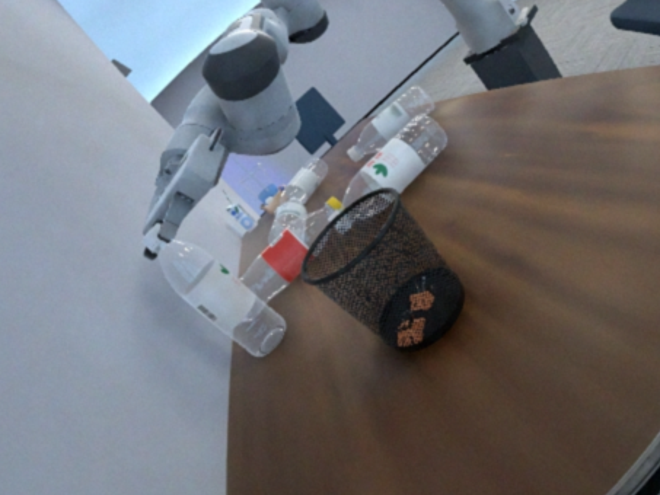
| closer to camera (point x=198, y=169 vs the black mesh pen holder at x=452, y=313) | The black mesh pen holder at x=452, y=313. |
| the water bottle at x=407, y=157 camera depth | 18.2 inches. |
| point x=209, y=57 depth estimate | 14.4 inches. |
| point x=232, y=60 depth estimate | 13.9 inches. |
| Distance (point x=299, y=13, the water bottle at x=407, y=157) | 17.2 inches. |
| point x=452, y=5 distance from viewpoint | 24.8 inches. |
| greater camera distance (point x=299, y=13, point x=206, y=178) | Point x=299, y=13. |
